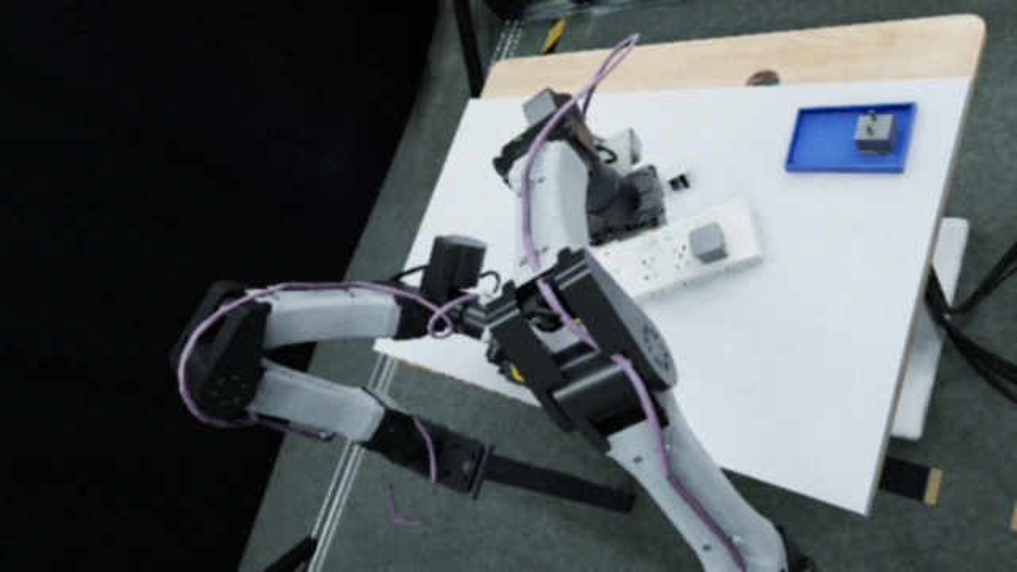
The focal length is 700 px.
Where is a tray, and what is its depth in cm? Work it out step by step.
Location: (831, 129)
Edge pixels: (791, 137), (911, 137)
Apparent size = 911 - 791 = 120 px
Real size: about 13.5 cm
Distance from the camera = focal length * real size / apparent size = 700 * 13.5 / 120 = 78.8 cm
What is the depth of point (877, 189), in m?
0.81
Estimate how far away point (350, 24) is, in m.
2.25
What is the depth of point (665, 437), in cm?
52.6
